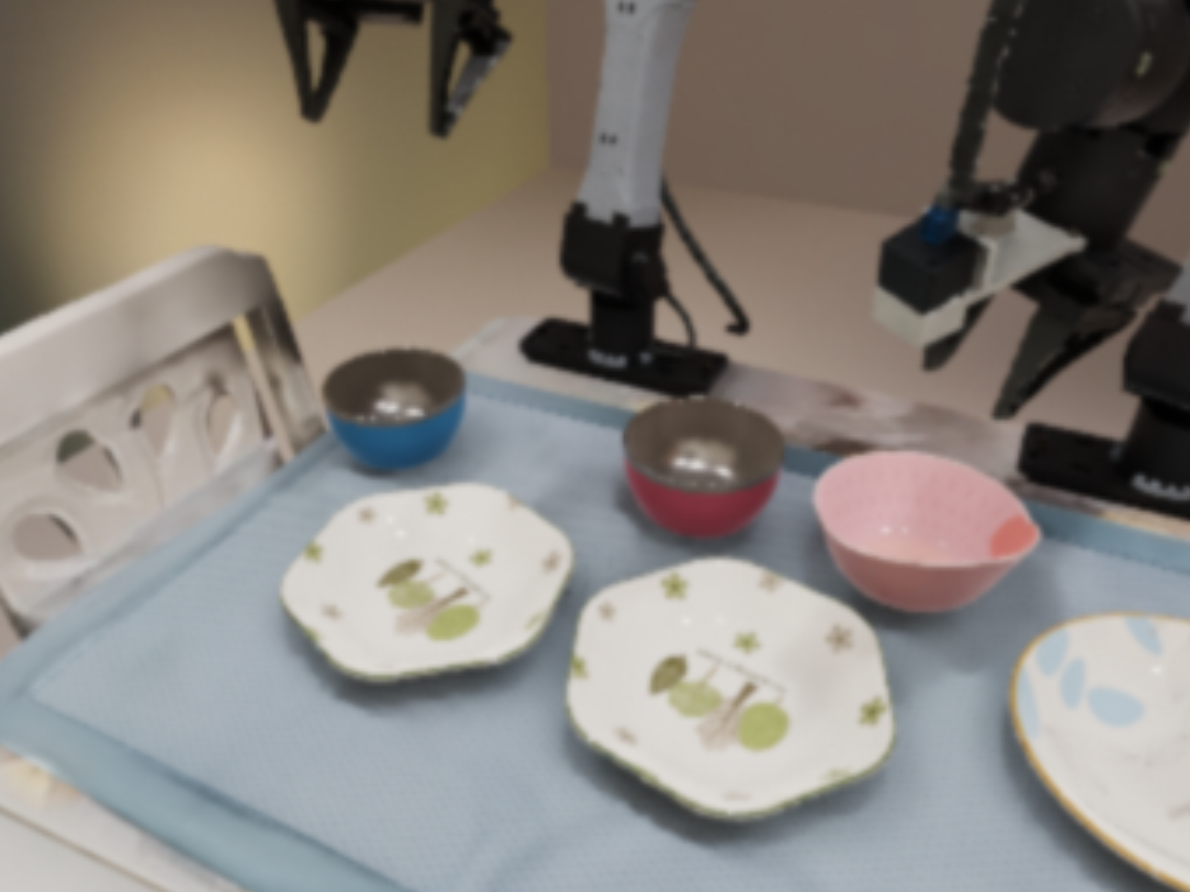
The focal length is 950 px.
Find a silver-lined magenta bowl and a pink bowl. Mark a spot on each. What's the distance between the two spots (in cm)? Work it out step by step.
Silver-lined magenta bowl: pixel (708, 470), depth ≈ 76.4 cm
Pink bowl: pixel (901, 515), depth ≈ 69.4 cm
Offset in the image plane ≈ 13.2 cm
Depth offset = 76.4 − 69.4 = 7.0 cm
Straight-line distance = √(offset in the image plane² + depth offset²) = √(13.2² + 7.0²) = 14.9 cm
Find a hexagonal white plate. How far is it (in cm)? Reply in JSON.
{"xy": [663, 697], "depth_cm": 57.9}
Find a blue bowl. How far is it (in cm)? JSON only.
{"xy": [400, 390], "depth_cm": 85.3}
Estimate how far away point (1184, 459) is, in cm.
69.6
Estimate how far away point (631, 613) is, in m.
0.619
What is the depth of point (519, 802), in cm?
52.6
